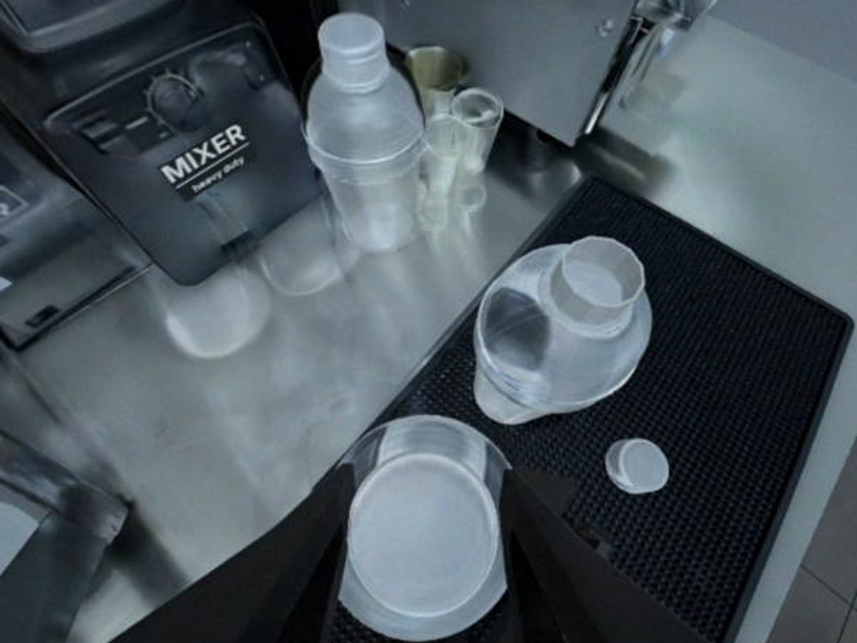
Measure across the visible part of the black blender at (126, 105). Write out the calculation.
Physical span ≈ 17.6 cm
Endpoints: (61, 166), (239, 2)
Span in pixels = √((239 - 61)² + (166 - 2)²) = 242 px
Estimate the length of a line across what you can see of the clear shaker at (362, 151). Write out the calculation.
Physical span ≈ 9.0 cm
Endpoints: (308, 151), (424, 151)
Span in pixels = 424 - 308 = 116 px
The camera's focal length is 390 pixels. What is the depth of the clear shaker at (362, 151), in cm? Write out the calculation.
Distance = focal length × physical span / span in pixels = 390 × 9.0 / 116 = 30.3 cm
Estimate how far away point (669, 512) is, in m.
0.311
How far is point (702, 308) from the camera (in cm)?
38.0
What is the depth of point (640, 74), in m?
0.453
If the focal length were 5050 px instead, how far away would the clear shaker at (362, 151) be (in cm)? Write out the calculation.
Distance = focal length × physical span / span in pixels = 5050 × 9.0 / 116 = 391.8 cm
